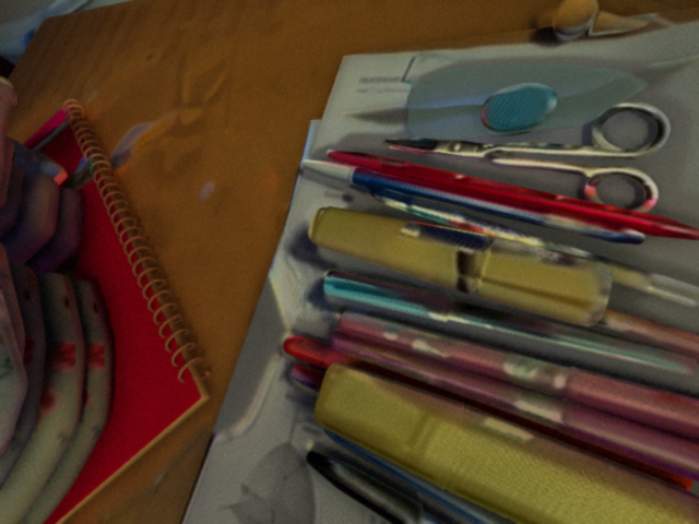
How far into the scene is the black pen @ (405,510), counting from the camera in mm?
Answer:
120 millimeters.
the metal scissors @ (576,151) further from lens than the pink marker @ (634,435)
Answer:
Yes.
Which of these two is further from the camera: point (82,209), point (333,342)?
Answer:
Point (82,209).
